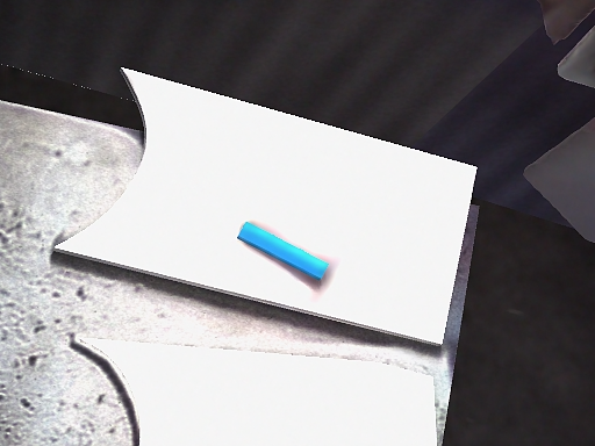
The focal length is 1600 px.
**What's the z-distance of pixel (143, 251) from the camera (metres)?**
roughly 1.73 metres

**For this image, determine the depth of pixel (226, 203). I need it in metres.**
roughly 1.78 metres

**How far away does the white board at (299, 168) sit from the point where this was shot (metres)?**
roughly 1.81 metres

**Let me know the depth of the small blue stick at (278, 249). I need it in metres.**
roughly 1.77 metres

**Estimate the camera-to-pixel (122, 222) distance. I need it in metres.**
roughly 1.74 metres

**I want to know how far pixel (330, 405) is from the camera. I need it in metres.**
roughly 1.75 metres

